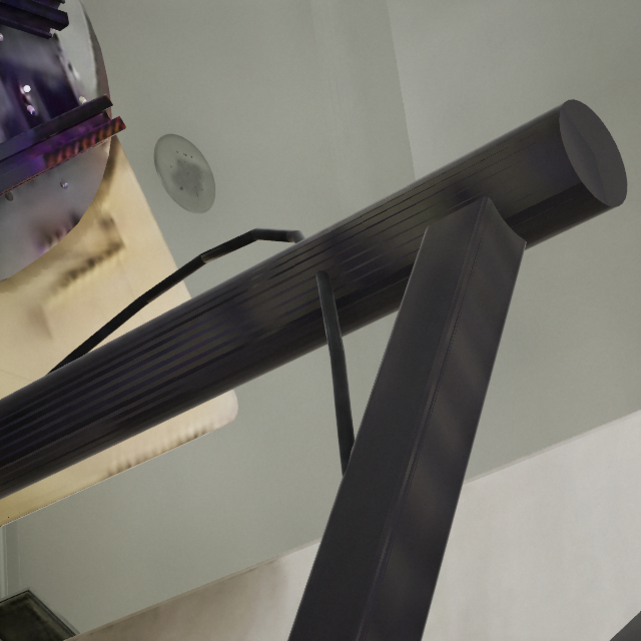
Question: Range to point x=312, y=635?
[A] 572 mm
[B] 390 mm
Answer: [B] 390 mm

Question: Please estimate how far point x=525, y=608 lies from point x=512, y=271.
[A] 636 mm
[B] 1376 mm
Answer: [A] 636 mm

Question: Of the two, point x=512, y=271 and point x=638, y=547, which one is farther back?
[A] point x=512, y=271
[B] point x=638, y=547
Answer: [B] point x=638, y=547

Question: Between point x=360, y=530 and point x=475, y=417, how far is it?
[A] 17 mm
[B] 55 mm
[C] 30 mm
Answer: [B] 55 mm

